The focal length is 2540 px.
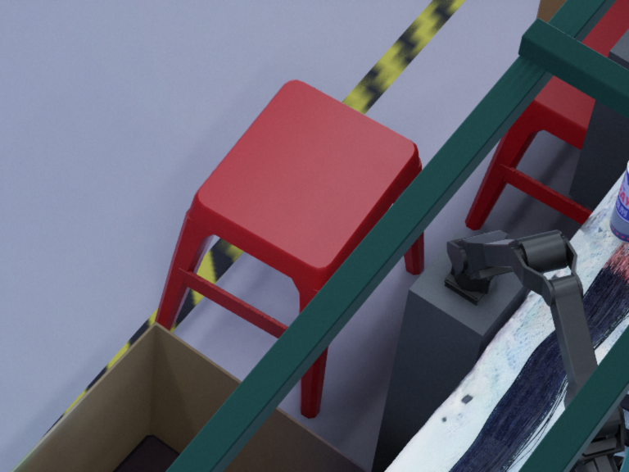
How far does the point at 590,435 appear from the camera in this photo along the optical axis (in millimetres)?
2552

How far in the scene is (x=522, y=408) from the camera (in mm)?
3886

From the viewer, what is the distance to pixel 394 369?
4.206 metres

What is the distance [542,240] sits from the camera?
3638 mm

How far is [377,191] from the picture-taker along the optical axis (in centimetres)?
451.0

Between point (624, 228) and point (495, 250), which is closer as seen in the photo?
point (495, 250)

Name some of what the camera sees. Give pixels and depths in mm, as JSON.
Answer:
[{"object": "wire sheaf", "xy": [535, 411], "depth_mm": 3885}, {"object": "red stool", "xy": [295, 165], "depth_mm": 4526}]

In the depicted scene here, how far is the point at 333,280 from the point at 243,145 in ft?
6.338

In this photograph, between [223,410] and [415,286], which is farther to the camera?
[415,286]

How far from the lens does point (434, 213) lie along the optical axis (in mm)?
2710

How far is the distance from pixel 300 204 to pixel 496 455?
810 mm

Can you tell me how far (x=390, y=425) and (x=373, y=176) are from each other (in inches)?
18.40

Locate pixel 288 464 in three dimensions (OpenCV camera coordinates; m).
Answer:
(-0.044, 0.390, 4.345)

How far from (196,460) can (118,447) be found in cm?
203.6

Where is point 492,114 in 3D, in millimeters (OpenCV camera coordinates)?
(194, -132, 2764)

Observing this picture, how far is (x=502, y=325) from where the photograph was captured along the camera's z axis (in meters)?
4.058

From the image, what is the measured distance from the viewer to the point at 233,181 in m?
4.497

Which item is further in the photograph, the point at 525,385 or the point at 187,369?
the point at 187,369
